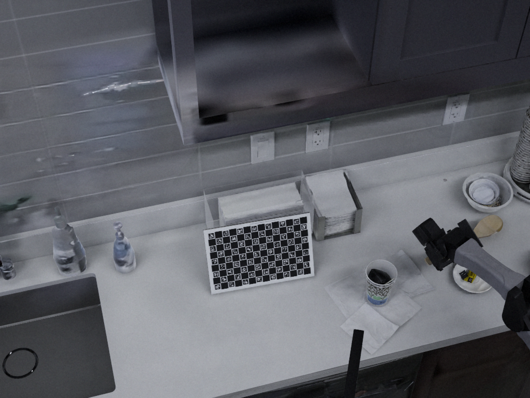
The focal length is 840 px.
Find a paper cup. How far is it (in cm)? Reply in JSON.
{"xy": [374, 295], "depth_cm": 236.6}
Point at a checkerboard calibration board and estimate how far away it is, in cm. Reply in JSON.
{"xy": [269, 241], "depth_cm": 240.8}
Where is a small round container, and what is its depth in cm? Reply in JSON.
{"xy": [486, 194], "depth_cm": 264.8}
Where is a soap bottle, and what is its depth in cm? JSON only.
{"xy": [65, 252], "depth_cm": 239.7}
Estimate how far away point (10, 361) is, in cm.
248.3
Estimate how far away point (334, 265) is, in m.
2.511
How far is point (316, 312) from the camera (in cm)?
239.9
